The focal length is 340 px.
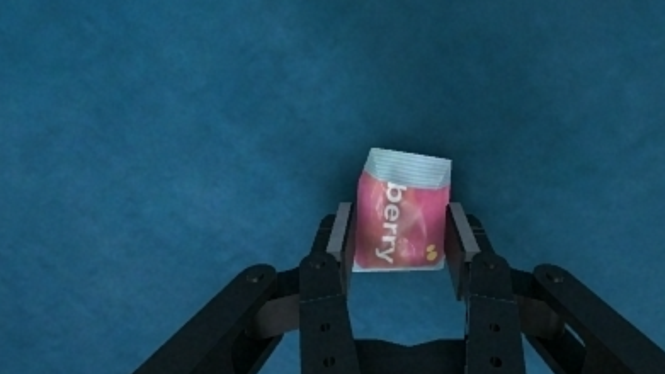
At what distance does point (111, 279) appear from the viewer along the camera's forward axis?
0.703ft

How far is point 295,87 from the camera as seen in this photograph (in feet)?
0.483

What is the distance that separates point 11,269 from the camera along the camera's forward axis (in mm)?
221

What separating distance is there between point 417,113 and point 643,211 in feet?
0.404

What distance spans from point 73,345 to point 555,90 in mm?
299

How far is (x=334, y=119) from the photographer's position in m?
0.151

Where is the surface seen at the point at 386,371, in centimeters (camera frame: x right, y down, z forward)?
(1.4, 4.1, 8.2)

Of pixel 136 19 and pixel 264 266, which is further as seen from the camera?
pixel 136 19

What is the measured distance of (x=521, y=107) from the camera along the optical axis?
0.435 feet

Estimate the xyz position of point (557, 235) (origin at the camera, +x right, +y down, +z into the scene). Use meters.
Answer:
(0.115, 0.024, 0.157)

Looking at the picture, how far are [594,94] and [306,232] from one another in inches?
5.86

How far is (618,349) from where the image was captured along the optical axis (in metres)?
0.075

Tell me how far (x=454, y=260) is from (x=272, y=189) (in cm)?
9.1

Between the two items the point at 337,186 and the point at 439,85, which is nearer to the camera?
the point at 439,85

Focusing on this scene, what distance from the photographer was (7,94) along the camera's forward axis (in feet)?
0.565

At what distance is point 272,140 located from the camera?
0.526ft

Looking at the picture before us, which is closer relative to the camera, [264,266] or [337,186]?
[264,266]
